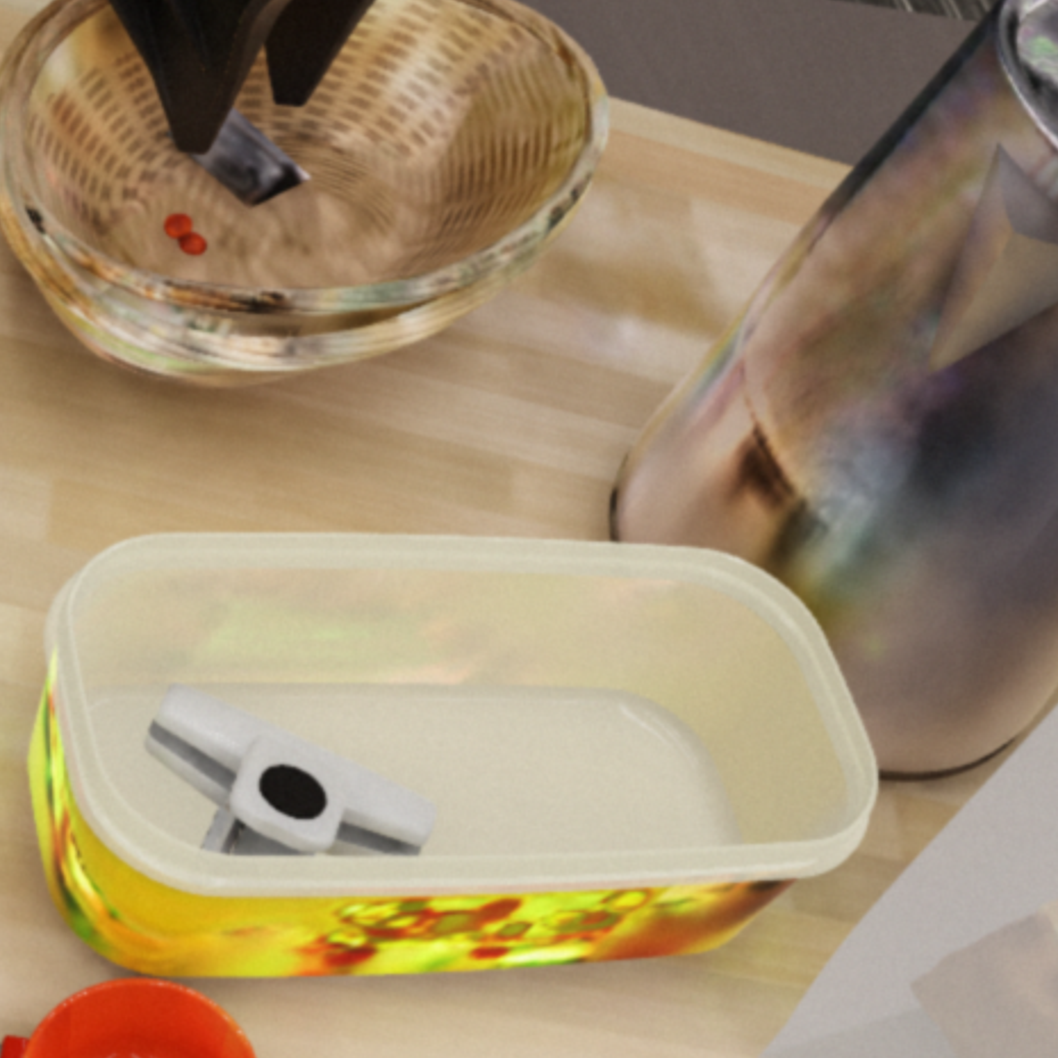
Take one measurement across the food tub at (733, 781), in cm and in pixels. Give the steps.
Actual span ≈ 23.8 cm
Edge pixels: (30, 754), (873, 754)
Span in pixels = 873 - 30 = 843 px
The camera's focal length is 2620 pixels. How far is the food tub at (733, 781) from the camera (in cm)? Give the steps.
Depth = focal length × actual span / span in pixels = 2620 × 23.8 / 843 = 74.0 cm
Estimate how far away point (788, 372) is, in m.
0.77
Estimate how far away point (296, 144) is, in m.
0.87
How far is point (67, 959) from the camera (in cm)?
68.6
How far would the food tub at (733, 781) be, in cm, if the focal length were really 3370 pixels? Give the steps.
Depth = focal length × actual span / span in pixels = 3370 × 23.8 / 843 = 95.1 cm
